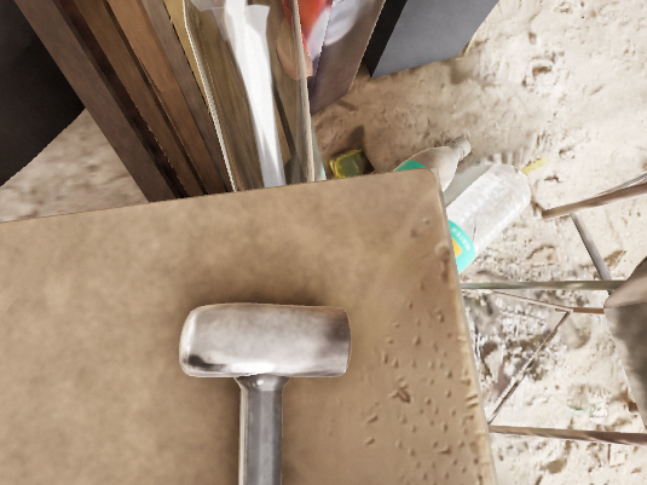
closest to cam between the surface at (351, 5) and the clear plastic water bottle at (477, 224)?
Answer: the surface at (351, 5)
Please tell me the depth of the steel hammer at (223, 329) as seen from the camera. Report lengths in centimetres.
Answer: Around 16.8cm.
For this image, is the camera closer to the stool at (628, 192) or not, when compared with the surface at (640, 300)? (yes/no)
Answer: no
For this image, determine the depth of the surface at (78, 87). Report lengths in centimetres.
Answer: The surface at (78, 87) sits about 36.0cm away.
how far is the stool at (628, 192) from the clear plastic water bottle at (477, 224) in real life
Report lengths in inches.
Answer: Around 6.1in, point to point.
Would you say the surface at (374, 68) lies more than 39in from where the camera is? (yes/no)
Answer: no
